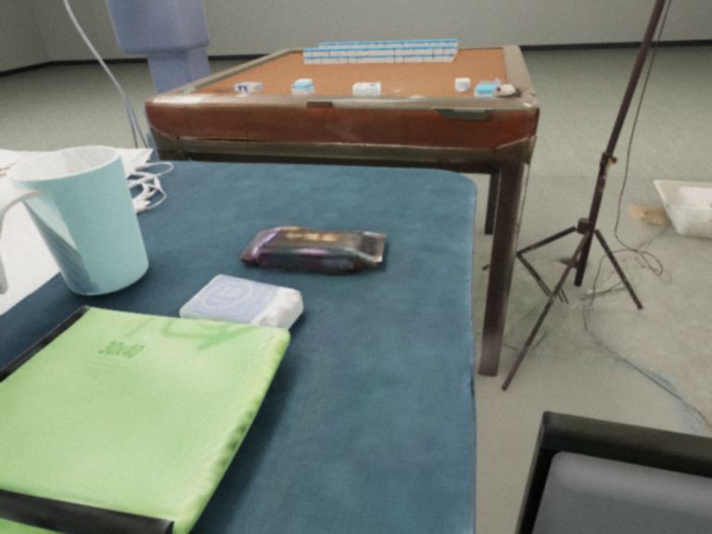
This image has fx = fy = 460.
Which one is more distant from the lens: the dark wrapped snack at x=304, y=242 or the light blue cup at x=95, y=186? The dark wrapped snack, I'd say.
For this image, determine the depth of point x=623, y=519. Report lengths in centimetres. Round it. Point x=623, y=519 sits about 33cm away.
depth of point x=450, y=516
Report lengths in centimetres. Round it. Looks like 21cm.
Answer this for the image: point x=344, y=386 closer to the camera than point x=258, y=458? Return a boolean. False
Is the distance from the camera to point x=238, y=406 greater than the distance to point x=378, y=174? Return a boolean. False
